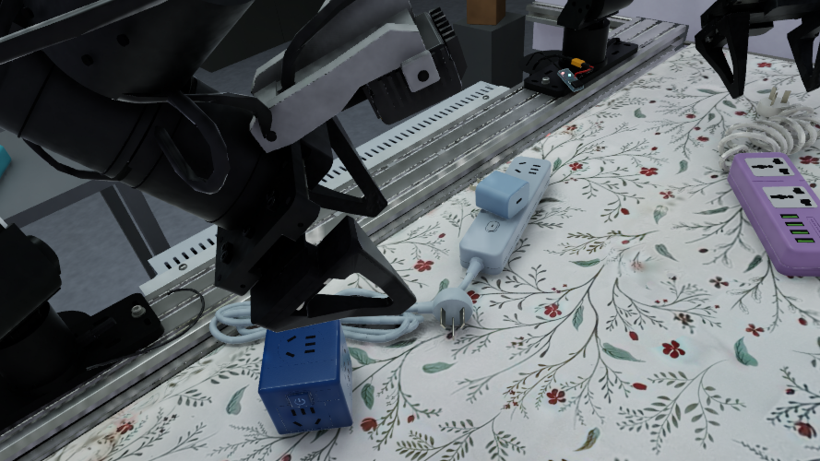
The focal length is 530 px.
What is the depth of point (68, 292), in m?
1.797
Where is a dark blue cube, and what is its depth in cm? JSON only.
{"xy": [316, 358], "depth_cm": 38.5}
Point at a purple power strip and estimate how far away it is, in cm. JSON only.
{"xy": [797, 215], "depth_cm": 46.7}
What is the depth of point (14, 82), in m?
0.186
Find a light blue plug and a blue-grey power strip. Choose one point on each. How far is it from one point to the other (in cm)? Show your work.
Light blue plug: at (489, 194), depth ~ 51.5 cm
Blue-grey power strip: at (489, 258), depth ~ 49.2 cm
Gap in the image plane ~ 6.3 cm
Depth gap = 51.5 - 49.2 = 2.3 cm
Distance = sqrt(gap in the image plane**2 + depth gap**2) = sqrt(6.3**2 + 2.3**2) = 6.7 cm
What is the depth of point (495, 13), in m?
1.407
